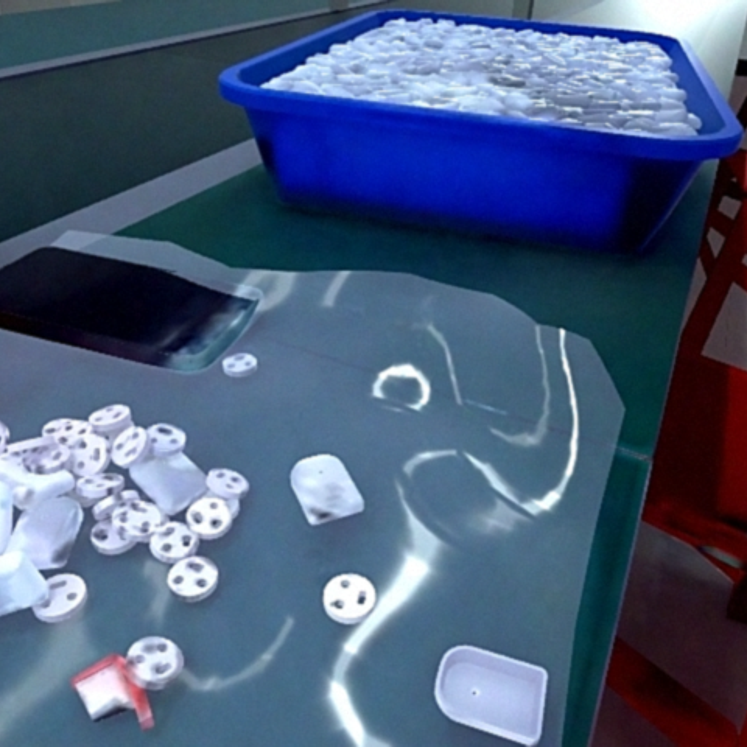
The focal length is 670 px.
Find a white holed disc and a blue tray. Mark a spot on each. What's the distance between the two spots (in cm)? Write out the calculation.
White holed disc: at (164, 540), depth ≈ 25.0 cm
Blue tray: at (582, 204), depth ≈ 47.6 cm
Difference in the image plane ≈ 29.1 cm
Depth difference = 47.6 - 25.0 = 22.6 cm
Straight-line distance = √(difference in the image plane² + depth difference²) = √(29.1² + 22.6²) = 36.8 cm
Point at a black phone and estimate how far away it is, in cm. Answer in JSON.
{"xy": [178, 308], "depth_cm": 38.0}
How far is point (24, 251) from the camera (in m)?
0.47
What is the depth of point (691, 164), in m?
0.44
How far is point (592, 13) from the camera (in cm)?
174.5
